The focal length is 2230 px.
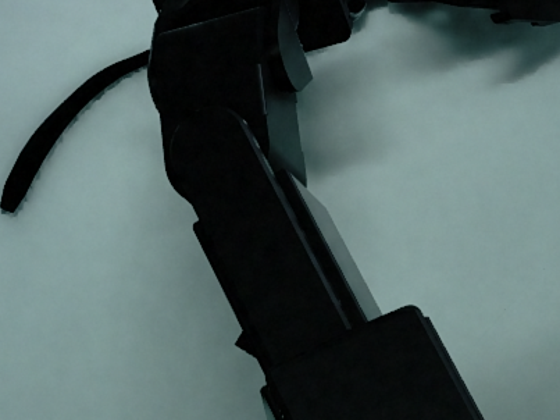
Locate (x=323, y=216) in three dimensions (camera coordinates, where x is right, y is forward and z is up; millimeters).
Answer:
(22, 1131, -3)

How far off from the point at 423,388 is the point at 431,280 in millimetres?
350

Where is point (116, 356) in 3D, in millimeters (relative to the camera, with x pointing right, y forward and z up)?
(-101, 1372, -90)

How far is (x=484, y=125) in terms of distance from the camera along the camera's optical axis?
138.8 cm

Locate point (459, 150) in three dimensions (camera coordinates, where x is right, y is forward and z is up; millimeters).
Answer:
(112, 1386, 37)

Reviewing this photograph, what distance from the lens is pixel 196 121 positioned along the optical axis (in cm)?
112.4

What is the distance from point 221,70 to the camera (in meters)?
1.14

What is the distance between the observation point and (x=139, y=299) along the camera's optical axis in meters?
1.38

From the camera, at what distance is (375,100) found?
1.40 m

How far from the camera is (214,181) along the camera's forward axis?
110.9cm

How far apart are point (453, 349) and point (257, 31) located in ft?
0.98

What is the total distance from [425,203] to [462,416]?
1.241 ft

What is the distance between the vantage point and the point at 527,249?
1369 mm

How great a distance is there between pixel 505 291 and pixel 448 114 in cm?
11.7

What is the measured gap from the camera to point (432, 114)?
1.39 metres

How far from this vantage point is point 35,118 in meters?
1.41
